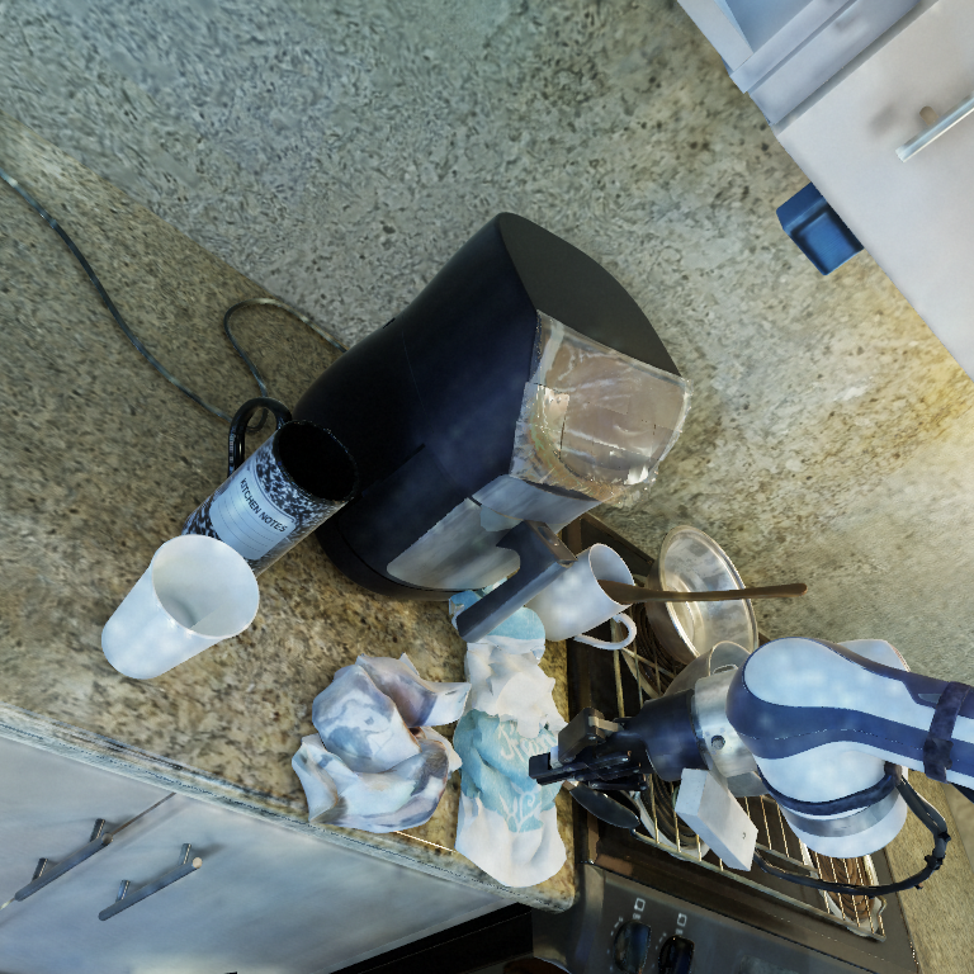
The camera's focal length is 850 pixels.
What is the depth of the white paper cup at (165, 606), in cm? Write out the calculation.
Real span ≈ 12.6 cm
Edges: (101, 640), (247, 564)
Span in pixels = √((247 − 101)² + (640 − 564)²) = 165 px
Distance = focal length × real span / span in pixels = 850 × 12.6 / 165 = 64.9 cm
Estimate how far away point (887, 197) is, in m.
0.667
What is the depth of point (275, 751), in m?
0.741
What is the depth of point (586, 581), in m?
1.042
